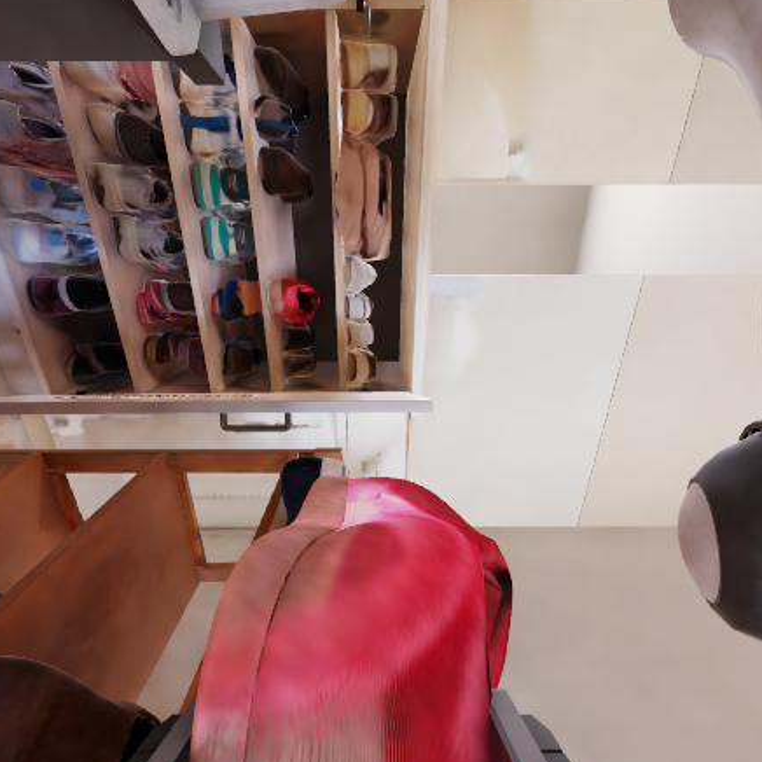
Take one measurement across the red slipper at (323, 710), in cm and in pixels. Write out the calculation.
Actual size ≈ 6.2 cm
Opposite edges: (196, 705), (488, 718)
Size in the image = √((488 − 196)² + (718 − 705)²) = 292 px
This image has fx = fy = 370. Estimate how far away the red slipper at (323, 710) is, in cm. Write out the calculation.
Depth = focal length × actual size ÷ size in the image = 370 × 6.2 ÷ 292 = 7.9 cm
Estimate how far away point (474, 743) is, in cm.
7.8
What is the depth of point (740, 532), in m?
0.177
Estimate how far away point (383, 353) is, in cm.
119.5
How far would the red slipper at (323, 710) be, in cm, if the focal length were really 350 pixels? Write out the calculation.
Depth = focal length × actual size ÷ size in the image = 350 × 6.2 ÷ 292 = 7.4 cm
